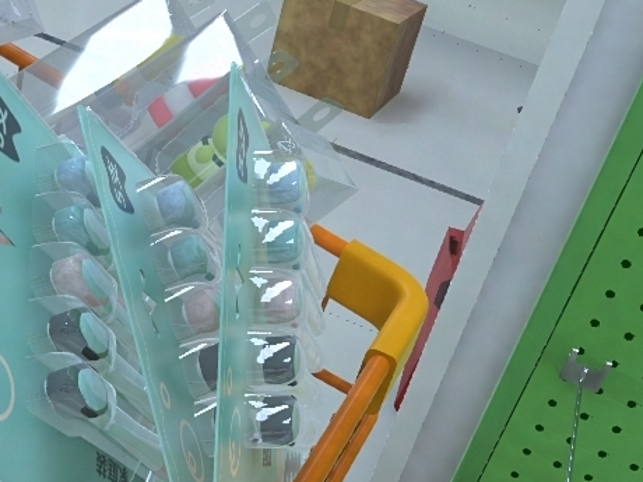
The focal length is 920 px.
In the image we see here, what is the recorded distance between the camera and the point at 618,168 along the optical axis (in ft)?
2.002

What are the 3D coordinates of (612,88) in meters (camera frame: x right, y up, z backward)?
(0.190, 0.098, -0.618)

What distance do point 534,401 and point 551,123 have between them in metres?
0.209

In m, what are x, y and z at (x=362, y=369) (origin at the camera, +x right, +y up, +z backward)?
(0.017, -0.055, -0.387)

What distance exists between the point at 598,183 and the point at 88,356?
0.444 meters

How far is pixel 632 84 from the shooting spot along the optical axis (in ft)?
2.012

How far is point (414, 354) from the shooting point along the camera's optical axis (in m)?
1.564

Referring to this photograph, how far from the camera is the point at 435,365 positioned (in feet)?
2.394

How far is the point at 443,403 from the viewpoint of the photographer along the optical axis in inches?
29.39

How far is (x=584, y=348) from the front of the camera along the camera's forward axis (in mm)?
664

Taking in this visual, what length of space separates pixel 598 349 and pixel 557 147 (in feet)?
0.486

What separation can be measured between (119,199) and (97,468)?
3.29 inches

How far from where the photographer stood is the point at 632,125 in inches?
23.54

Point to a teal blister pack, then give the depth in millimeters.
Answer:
[263,419], 250 millimeters

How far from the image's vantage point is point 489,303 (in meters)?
0.701
